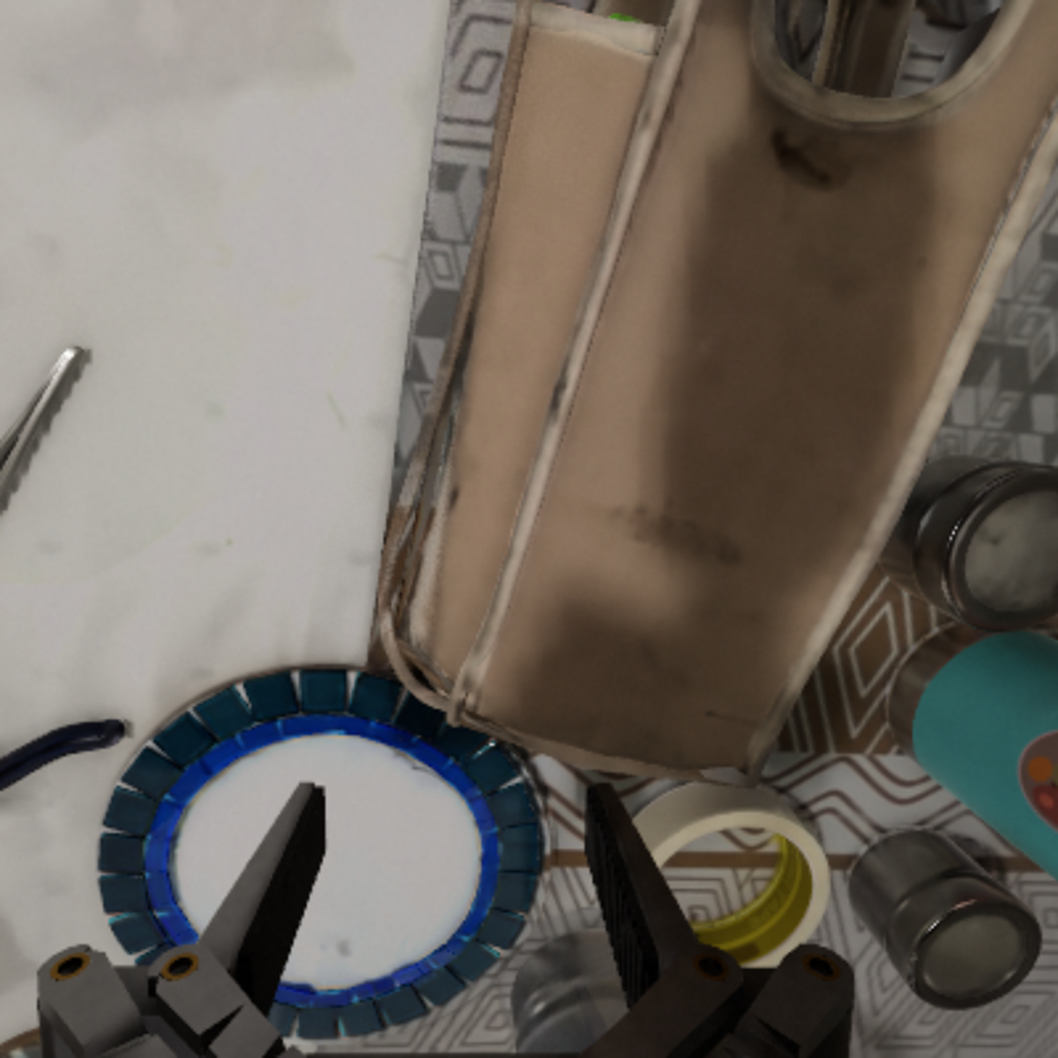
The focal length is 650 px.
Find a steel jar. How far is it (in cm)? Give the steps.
Pixel: (935, 892)
Edges: (894, 965), (986, 873)
Apparent size = sqrt((986 - 894)^2 + (965 - 873)^2) = 130 px
True size: about 6.0 cm
Depth = focal length * true size / apparent size = 650 * 6.0 / 130 = 30.0 cm
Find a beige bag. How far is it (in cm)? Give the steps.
Pixel: (704, 493)
Edges: (460, 289), (946, 407)
Apparent size = sqrt((946 - 460)^2 + (407 - 289)^2) = 500 px
True size: about 14.9 cm
Depth = focal length * true size / apparent size = 650 * 14.9 / 500 = 19.4 cm
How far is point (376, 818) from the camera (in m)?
0.296
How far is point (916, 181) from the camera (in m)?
0.190
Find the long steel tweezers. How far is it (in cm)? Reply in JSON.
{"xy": [27, 424], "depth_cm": 23.8}
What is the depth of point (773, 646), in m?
0.214
